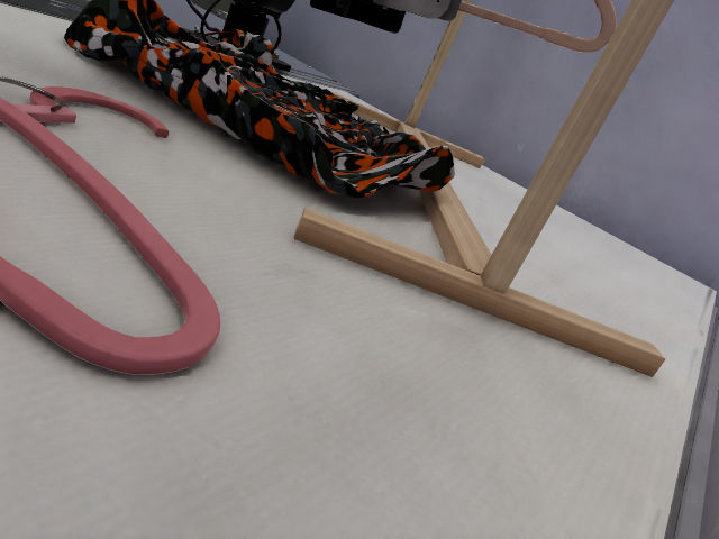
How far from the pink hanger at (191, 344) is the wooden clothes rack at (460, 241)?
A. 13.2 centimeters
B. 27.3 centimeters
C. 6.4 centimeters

B

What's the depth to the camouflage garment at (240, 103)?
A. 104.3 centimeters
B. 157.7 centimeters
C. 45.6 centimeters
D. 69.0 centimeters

C

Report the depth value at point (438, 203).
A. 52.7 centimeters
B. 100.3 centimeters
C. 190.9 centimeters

A

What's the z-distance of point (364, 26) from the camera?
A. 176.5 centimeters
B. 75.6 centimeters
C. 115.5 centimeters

C

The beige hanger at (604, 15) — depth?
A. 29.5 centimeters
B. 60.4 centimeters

B

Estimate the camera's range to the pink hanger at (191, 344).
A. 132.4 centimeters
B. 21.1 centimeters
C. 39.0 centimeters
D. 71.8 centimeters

B

